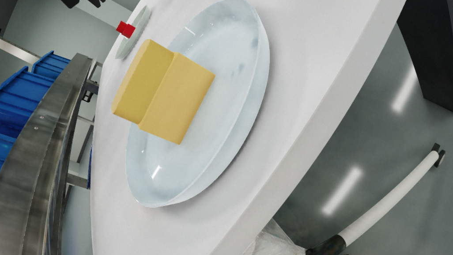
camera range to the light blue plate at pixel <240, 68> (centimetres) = 16.8
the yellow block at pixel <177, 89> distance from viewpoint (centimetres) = 17.6
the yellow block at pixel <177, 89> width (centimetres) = 6.2
